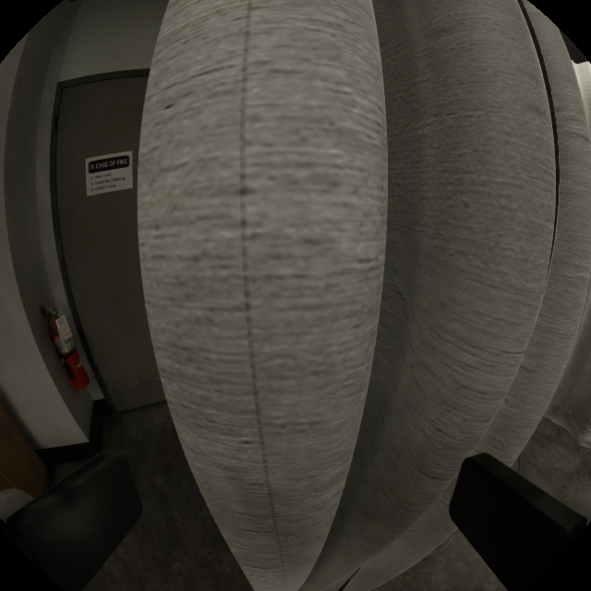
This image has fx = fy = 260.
Which one is less deep in the scene, point x=558, y=254 or point x=364, y=176?
Answer:
point x=364, y=176
How far does point x=557, y=377 lie from the point of view of this shot? Use metres. A rough figure will do. Just the number.
Answer:
0.14
I'd like to know the distance between point x=505, y=271 and point x=366, y=245. Use metres. A rough figure will do. Just the number.
Answer:
0.08
What's the camera's distance to point x=391, y=401? Use metres. A rough figure will do. Just the number.
Answer:
0.16
How far into the scene is point x=505, y=271, counting from the camera? Use metres. A rough figure will do. Just the number.
Answer:
0.09
